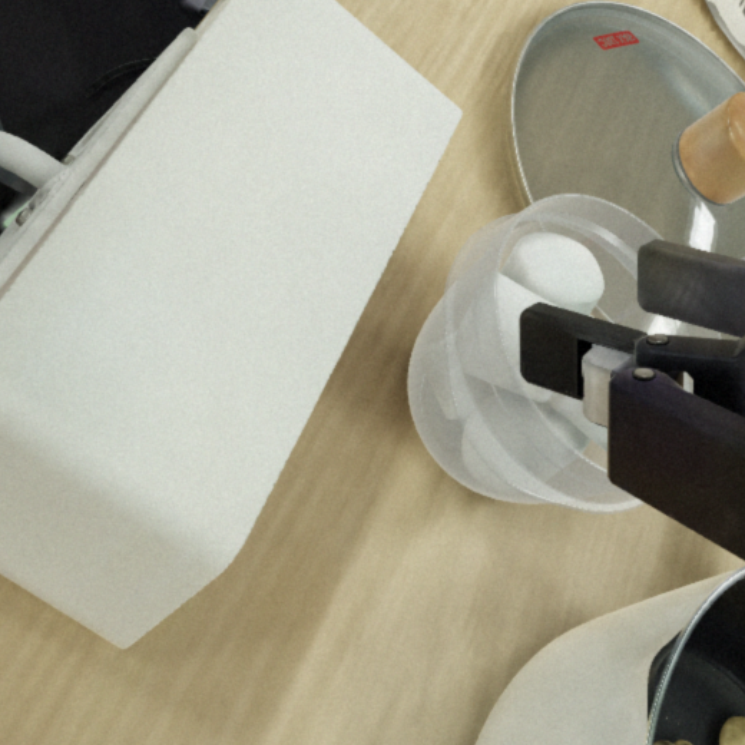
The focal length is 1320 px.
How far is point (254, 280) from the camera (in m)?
0.33
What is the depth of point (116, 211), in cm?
31.0
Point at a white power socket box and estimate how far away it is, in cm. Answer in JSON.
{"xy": [186, 310], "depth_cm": 31.1}
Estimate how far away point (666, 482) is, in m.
0.29
